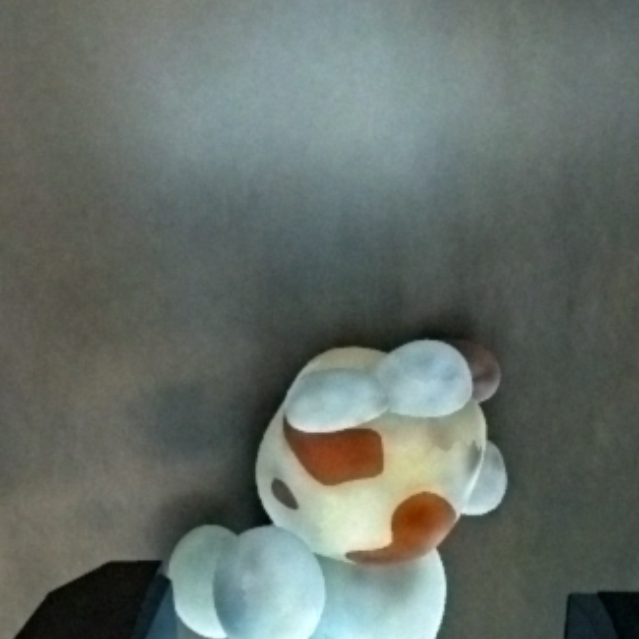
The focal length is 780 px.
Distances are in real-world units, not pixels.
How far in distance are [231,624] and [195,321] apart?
0.04 m

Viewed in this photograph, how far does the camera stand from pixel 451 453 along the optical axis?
0.394 ft

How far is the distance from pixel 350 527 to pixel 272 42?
70mm

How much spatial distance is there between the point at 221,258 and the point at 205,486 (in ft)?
0.14

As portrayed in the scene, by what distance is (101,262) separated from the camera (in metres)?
0.12

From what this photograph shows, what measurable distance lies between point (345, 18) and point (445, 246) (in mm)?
44

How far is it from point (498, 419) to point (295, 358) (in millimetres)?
46

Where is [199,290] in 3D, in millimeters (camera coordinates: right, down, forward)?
(-18, -5, 124)

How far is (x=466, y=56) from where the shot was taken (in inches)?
4.50

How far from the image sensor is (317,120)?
0.11 m

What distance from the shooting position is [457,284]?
137 mm

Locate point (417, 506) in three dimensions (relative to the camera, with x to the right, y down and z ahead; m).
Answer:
(0.014, 0.025, 0.118)

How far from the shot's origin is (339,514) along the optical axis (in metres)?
0.12

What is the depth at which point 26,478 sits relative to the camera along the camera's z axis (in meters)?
0.13

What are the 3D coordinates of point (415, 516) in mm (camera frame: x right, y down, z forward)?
(14, 27, 119)

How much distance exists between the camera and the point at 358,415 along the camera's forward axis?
0.372 feet

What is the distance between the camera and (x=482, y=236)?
13.3 cm

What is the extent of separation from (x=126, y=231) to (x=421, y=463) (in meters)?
0.05
